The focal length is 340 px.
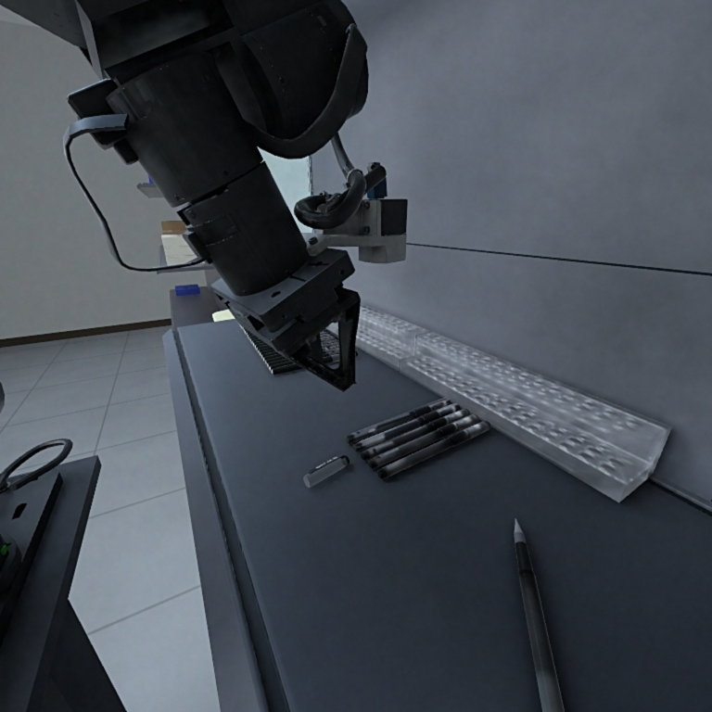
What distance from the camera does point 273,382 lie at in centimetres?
50.2

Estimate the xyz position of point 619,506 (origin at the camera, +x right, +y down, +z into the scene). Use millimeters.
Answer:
(220, 126, 285)

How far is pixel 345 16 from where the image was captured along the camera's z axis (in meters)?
0.172

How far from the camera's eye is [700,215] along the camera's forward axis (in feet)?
0.838

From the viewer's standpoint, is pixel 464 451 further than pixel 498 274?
No

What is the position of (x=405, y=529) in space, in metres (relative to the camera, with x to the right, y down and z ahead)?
(0.039, 0.136, 0.268)

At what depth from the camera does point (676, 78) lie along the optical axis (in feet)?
0.825

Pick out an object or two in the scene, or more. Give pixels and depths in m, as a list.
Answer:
- clear pen rack (388,339): 0.587 m

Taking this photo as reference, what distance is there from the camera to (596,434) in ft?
1.057

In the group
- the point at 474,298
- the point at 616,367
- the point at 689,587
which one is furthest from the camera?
the point at 474,298

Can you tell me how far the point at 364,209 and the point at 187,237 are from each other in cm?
11.9

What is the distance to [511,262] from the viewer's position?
39.6 cm

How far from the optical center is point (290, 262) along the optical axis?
200mm

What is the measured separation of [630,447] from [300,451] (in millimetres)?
305

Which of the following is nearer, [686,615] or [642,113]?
[686,615]

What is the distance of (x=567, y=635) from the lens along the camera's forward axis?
200 millimetres

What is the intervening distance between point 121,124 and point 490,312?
1.309 feet

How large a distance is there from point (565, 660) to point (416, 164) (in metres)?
0.538
